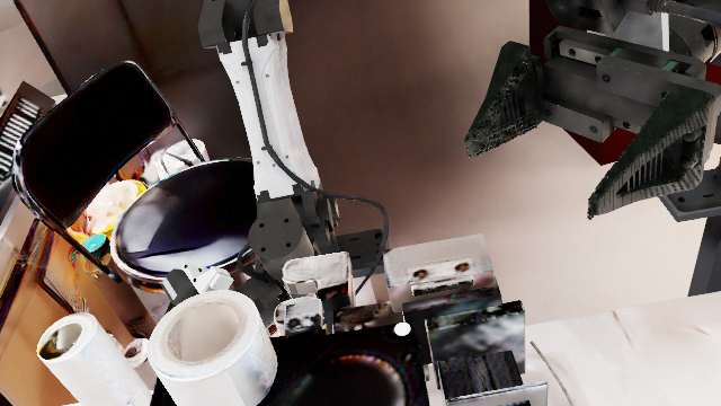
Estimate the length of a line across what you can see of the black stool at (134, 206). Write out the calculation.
Real size ≈ 35.7 cm
Edges: (89, 260), (191, 139)
Apparent size = √((191 - 89)² + (260 - 139)²) = 158 px
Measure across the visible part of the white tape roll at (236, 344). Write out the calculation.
Real size ≈ 6.6 cm
Edges: (147, 347), (273, 347)
Apparent size = 273 - 147 = 126 px
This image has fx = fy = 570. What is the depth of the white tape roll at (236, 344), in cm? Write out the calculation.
Distance = focal length · real size / apparent size = 570 · 6.6 / 126 = 29.9 cm
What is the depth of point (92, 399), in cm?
51.8
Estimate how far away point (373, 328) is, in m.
0.335
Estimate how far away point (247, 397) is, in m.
0.302
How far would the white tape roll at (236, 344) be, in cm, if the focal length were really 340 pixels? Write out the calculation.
Distance = focal length · real size / apparent size = 340 · 6.6 / 126 = 17.8 cm
